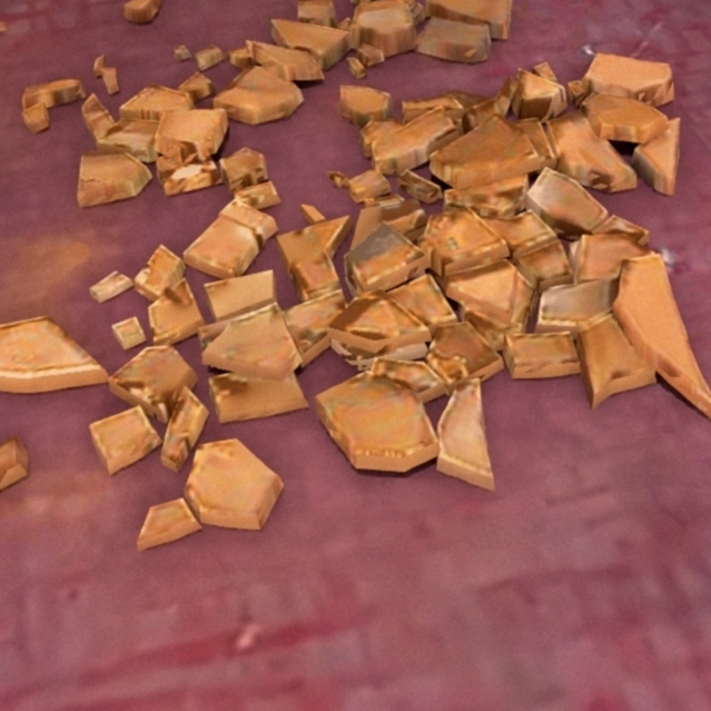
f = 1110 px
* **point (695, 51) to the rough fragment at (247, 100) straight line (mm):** 113
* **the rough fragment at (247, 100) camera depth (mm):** 272
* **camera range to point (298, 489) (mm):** 204
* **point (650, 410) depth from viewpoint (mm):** 209
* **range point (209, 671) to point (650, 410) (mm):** 94
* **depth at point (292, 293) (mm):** 235
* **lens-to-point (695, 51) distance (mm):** 278
